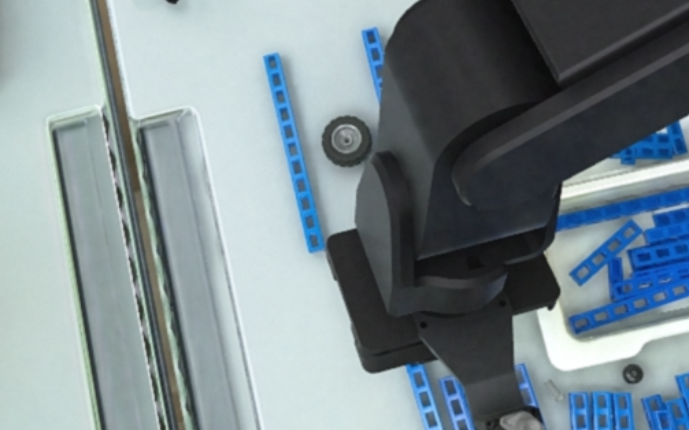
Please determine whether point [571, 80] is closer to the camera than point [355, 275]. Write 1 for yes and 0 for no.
1
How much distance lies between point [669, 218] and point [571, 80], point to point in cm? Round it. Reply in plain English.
Somewhere around 29 cm.
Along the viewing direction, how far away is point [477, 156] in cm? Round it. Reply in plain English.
37 cm or so.
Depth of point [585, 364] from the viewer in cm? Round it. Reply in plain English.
Maybe 58 cm.
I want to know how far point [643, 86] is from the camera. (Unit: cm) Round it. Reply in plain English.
Looks like 36 cm.
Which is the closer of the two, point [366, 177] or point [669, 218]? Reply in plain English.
Point [366, 177], it seems.
